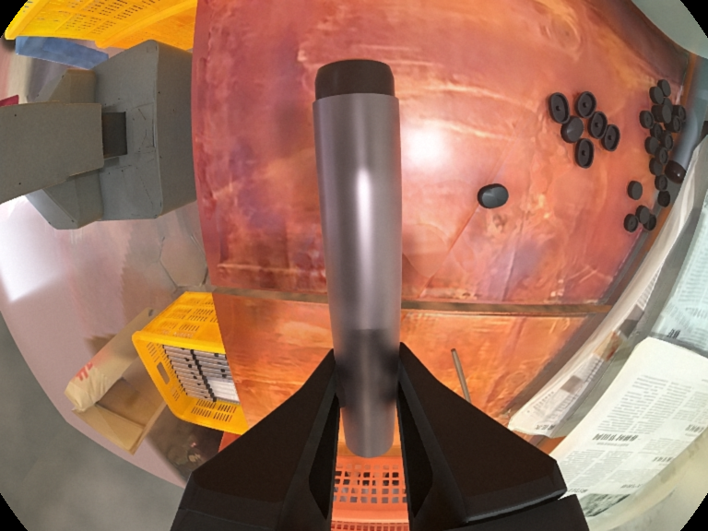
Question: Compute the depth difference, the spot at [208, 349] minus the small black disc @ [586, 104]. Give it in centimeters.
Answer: 58.5 cm

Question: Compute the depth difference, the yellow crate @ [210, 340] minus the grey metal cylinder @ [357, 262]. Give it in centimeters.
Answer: 68.7 cm

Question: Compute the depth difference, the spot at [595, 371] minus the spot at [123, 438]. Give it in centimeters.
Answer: -57.6 cm

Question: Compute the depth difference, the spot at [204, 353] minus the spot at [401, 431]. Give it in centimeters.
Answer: 75.5 cm

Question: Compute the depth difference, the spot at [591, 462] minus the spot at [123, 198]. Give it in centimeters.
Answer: -43.4 cm

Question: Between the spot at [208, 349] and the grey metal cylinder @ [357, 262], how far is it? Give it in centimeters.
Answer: 78.9 cm

